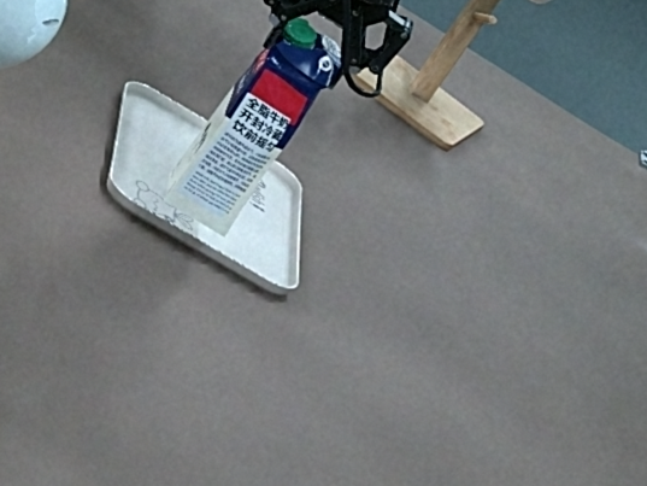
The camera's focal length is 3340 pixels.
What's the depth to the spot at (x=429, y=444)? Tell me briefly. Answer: About 327 centimetres from the camera.
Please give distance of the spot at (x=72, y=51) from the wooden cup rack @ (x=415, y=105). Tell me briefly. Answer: 60 centimetres or so.
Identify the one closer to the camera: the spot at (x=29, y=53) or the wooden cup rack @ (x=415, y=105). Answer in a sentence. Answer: The spot at (x=29, y=53) is closer to the camera.
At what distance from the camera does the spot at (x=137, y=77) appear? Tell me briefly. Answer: Approximately 362 centimetres.
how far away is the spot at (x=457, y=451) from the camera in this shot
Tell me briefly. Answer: 329 centimetres, roughly.
